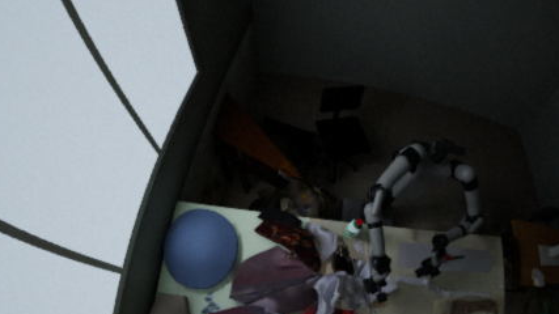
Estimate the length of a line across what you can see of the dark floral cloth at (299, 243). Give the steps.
True size: about 35.7 cm
Endpoints: (264, 220), (320, 258)
Apparent size = sqrt((320 - 264)^2 + (258 - 220)^2) = 68 px
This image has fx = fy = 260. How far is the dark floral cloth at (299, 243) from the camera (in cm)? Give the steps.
Distance = focal length * true size / apparent size = 260 * 35.7 / 68 = 136.5 cm
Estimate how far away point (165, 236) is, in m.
1.408
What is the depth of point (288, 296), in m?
1.185
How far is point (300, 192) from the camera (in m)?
1.873
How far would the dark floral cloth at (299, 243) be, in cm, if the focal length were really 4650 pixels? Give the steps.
Distance = focal length * true size / apparent size = 4650 * 35.7 / 68 = 2441.2 cm
